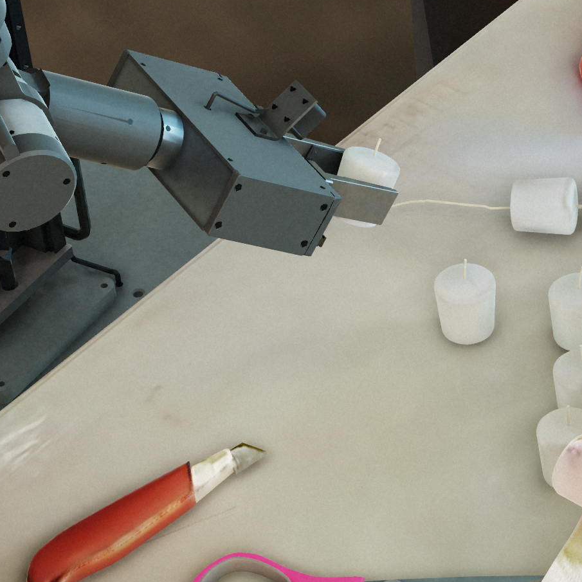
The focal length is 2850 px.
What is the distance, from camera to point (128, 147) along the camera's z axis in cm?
171.1

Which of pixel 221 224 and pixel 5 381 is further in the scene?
pixel 5 381

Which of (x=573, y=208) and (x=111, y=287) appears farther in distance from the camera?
(x=111, y=287)

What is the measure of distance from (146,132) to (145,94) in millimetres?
67

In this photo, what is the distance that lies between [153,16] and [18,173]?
1.905 metres

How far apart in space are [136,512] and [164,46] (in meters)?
1.764

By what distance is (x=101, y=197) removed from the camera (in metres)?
2.658

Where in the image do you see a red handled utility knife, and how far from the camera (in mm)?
(188, 481), 1731 mm

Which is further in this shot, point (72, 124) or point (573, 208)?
point (573, 208)

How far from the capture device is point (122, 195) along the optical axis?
2656 mm

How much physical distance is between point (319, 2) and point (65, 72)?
0.322 meters

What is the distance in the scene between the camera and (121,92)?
1715 millimetres

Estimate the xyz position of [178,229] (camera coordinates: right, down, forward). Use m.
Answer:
(-0.103, -0.056, 2.608)

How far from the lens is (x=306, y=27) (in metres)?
3.426

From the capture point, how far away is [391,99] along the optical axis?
3.297 metres

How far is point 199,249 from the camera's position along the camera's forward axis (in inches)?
101.71

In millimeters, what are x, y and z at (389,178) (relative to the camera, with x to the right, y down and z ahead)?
(63, -73, 1838)

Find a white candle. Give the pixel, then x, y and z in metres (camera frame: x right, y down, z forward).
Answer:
(537, 201), at (0.163, -0.059, 1.880)

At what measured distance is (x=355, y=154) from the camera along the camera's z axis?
6.045 ft
